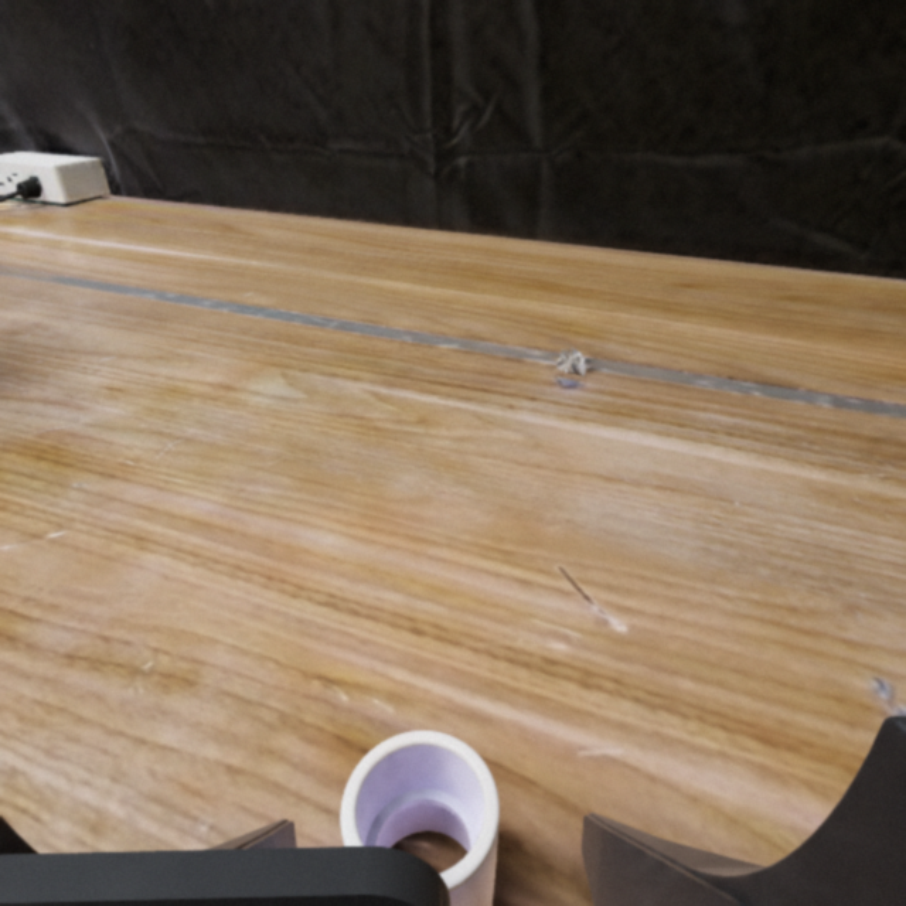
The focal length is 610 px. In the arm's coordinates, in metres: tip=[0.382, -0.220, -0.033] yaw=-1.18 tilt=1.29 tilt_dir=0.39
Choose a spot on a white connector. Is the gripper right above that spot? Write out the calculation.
White connector: pixel (394, 789)
Going straight down, the gripper lands at: (441, 878)
Offset right in the picture ≈ -0.010 m
Offset up in the picture ≈ 0.009 m
Picture right, in the arm's axes = (cos(yaw), sin(yaw)) = (cos(-1.18), sin(-1.18)) = (0.381, -0.925)
Picture up, in the arm's axes = (-sin(yaw), cos(yaw)) = (0.925, 0.381)
Move = offset right × picture right + offset up × picture up = -0.010 × (0.381, -0.925) + 0.009 × (0.925, 0.381) = (0.005, 0.013) m
Target = tip + move = (0.382, -0.220) + (0.005, 0.013) = (0.387, -0.207) m
Distance to move = √(0.005² + 0.013²) = 0.014 m
Lined up (within 0.02 m)? 0.014 < 0.02, so yes
